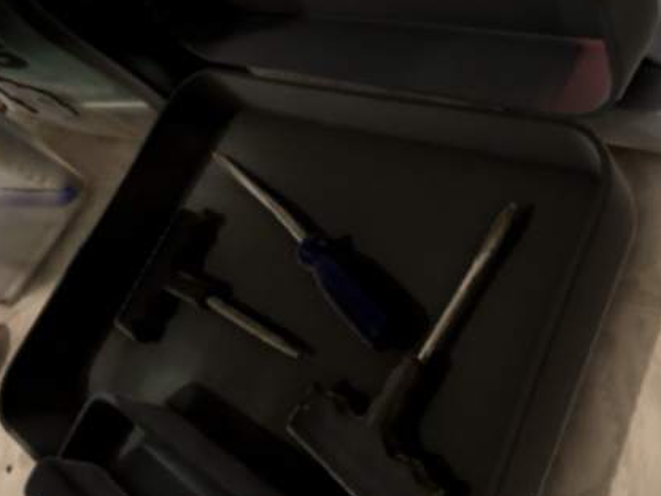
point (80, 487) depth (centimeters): 34
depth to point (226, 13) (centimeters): 44
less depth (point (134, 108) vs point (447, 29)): point (447, 29)
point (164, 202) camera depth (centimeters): 47
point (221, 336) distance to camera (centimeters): 40
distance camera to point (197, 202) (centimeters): 46
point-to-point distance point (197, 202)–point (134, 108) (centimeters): 9
